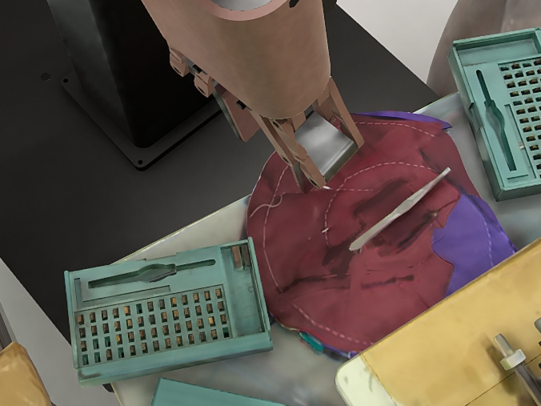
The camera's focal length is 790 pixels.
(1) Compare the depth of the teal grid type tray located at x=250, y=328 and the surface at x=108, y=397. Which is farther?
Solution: the surface at x=108, y=397
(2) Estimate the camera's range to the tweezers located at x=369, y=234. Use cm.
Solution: 50.9 centimetres
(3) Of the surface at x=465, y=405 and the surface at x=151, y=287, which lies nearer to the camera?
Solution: the surface at x=465, y=405
